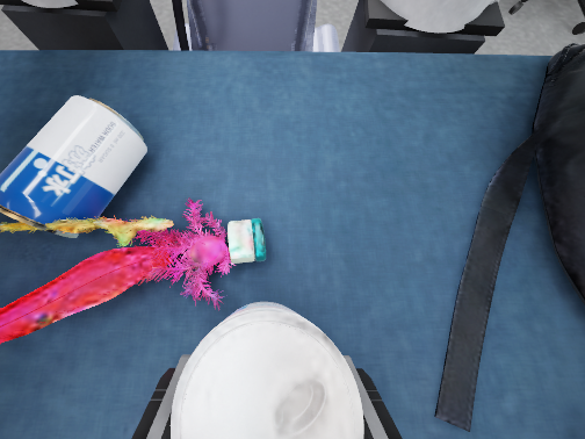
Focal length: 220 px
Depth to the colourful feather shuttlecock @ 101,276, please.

14.1 cm.

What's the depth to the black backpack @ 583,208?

23.5 cm.

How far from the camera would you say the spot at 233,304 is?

18.5 cm.

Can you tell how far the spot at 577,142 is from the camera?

25.0 cm.

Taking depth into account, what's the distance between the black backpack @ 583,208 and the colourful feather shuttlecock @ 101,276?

40.6 cm.

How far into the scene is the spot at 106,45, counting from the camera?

28.9 cm.

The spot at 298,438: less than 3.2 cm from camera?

Nope.

